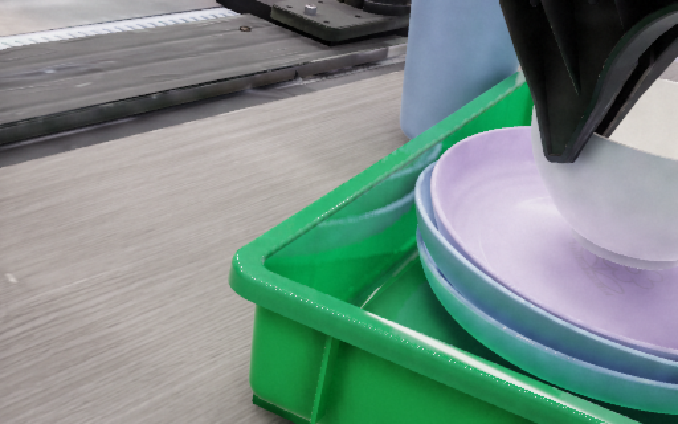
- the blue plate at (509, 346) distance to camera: 49.4 cm.
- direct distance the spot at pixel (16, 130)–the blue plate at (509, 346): 33.2 cm.
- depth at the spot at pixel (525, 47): 49.2 cm.
